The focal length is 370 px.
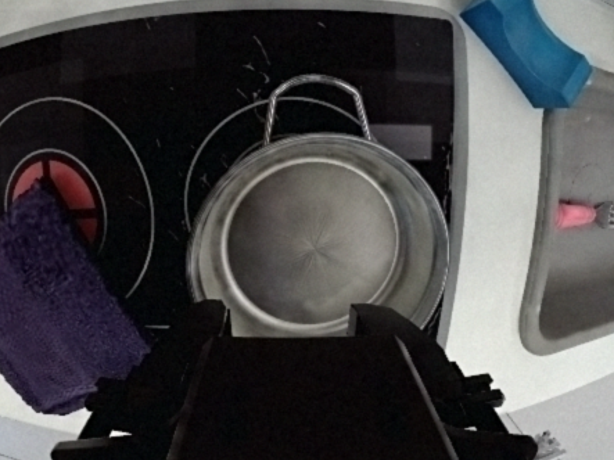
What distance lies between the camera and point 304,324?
16.6 centimetres

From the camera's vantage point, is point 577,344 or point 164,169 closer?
point 164,169

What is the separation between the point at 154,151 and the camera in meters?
0.140

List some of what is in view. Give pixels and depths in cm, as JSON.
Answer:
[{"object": "purple fabric", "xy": [40, 306], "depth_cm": 13.9}, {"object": "fork", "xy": [580, 218], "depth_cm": 23.3}]

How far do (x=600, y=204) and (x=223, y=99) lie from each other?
1.043 feet

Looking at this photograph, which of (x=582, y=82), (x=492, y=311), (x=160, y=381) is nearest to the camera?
(x=160, y=381)

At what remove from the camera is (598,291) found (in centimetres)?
24.0

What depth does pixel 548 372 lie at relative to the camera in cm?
20.7

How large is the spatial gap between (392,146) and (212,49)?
0.086 meters

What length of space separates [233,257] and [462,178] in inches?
4.30

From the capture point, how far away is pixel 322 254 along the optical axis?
0.158m

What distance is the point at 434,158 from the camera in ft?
0.505

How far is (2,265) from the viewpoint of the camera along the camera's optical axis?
132 mm

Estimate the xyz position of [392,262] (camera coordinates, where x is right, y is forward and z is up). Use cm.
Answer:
(3.9, 16.3, -1.5)

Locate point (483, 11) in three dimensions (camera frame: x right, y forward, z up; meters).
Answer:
(0.077, 0.125, 0.092)

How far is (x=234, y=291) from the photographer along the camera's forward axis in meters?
0.158

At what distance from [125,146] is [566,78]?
0.652ft
